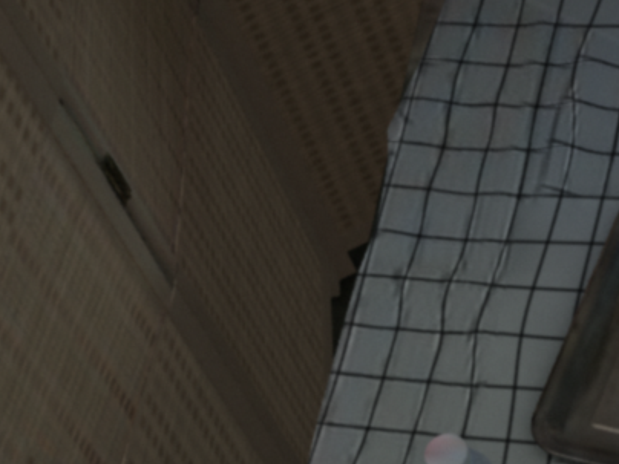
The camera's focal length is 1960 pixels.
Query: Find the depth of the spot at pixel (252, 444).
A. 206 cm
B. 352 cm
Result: A. 206 cm
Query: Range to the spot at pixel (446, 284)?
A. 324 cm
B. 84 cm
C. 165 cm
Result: C. 165 cm
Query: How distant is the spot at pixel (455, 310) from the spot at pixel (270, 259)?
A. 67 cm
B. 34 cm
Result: A. 67 cm
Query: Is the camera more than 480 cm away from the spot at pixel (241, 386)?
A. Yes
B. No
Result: B. No
